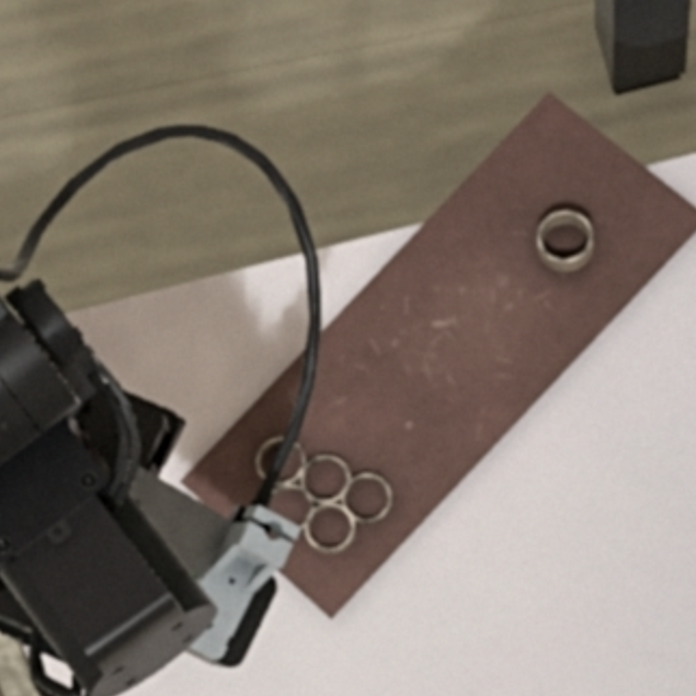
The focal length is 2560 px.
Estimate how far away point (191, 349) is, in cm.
123.5
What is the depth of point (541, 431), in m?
1.188
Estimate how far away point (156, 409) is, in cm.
103.0
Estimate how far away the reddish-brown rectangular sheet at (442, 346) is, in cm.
123.6
